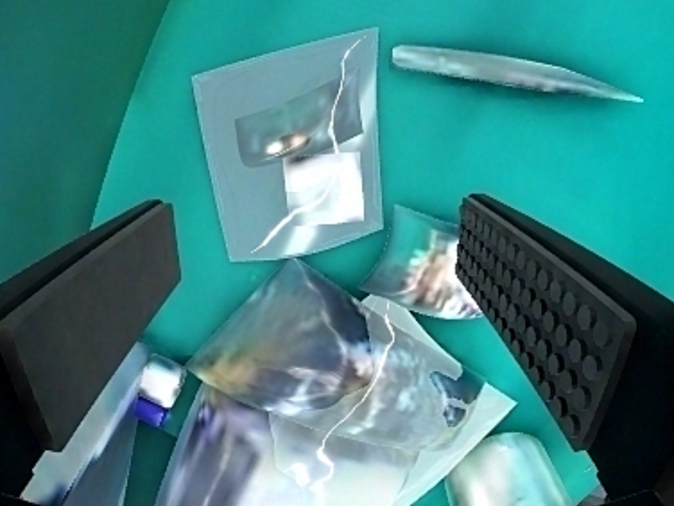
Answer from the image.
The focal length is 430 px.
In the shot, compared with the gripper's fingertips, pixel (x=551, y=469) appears lower.
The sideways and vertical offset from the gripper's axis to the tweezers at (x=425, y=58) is 3.6cm to the right and 4.9cm up.
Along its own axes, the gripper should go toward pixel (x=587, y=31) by 10.3cm to the right and 7.0cm up.
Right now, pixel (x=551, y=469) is 16.4cm from the gripper tips.
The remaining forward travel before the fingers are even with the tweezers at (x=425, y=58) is 3.7cm.
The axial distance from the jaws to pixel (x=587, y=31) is 4.1cm.
